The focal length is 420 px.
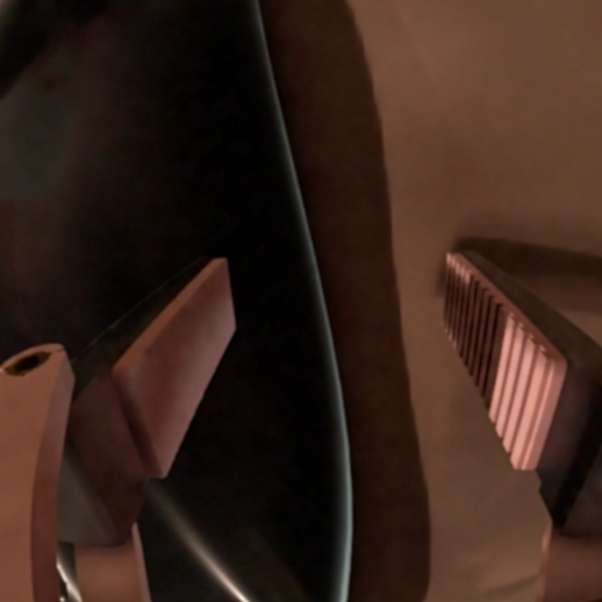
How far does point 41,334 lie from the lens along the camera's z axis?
0.126 meters

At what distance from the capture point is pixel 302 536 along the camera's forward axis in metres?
0.126

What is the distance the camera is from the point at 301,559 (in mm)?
125

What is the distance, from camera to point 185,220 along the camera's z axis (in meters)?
0.117

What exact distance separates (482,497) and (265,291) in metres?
0.118

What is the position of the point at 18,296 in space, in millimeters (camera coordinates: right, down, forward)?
(-98, -7, 125)

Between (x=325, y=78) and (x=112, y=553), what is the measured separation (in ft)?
0.486

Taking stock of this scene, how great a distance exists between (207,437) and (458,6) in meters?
0.181

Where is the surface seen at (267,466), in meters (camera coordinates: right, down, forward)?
(-0.011, 0.051, 0.124)

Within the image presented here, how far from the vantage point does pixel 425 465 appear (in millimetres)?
145

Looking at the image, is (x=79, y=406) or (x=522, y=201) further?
(x=522, y=201)

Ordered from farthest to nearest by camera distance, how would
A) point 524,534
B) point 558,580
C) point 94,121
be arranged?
point 524,534 > point 94,121 > point 558,580

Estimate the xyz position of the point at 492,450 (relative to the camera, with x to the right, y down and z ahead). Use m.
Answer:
(0.074, 0.055, 0.142)

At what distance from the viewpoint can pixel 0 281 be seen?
124 mm

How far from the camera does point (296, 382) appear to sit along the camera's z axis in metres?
0.127

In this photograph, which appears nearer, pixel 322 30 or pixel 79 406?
pixel 79 406

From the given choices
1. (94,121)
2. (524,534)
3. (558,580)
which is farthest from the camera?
(524,534)

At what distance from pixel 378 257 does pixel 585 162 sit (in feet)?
0.299

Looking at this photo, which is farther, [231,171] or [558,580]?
[231,171]

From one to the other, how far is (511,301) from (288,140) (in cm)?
10.0

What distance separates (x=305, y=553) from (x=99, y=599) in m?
0.104

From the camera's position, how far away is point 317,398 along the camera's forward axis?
132 millimetres

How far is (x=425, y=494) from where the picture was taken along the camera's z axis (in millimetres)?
146
